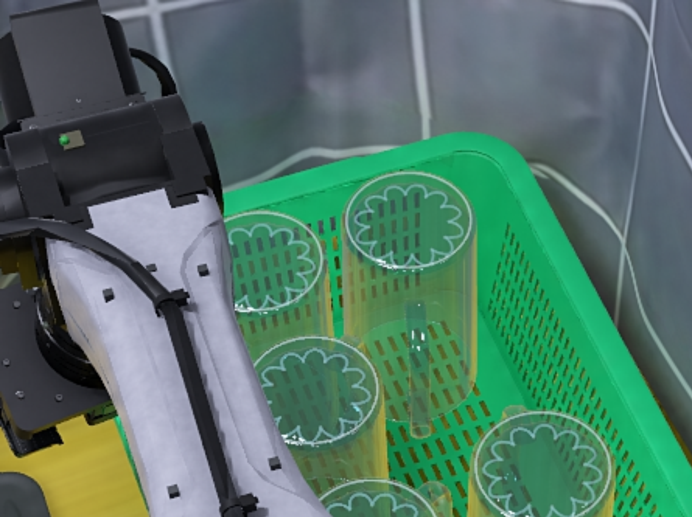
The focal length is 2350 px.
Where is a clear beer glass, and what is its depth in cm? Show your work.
Pixel: (431, 275)
Endpoints: (407, 170), (412, 435)
Apparent size = √((412 - 407)² + (435 - 170)²) = 265 px
True size ≈ 14.4 cm
Depth = focal length × true size / apparent size = 2350 × 14.4 / 265 = 127.7 cm
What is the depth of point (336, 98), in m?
1.349
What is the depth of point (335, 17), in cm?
129.4
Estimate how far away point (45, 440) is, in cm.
103.6
